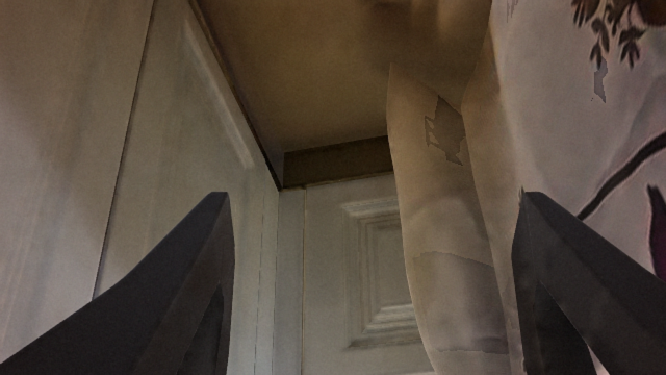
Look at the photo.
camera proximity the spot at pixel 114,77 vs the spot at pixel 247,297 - The spot at pixel 114,77.
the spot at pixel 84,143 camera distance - 0.56 meters.
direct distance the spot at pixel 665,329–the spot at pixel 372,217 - 0.99 meters.
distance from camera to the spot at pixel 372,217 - 1.06 meters.
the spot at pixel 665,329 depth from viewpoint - 0.08 meters.
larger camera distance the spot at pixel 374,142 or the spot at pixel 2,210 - The spot at pixel 374,142.
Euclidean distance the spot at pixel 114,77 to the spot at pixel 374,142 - 0.55 meters.
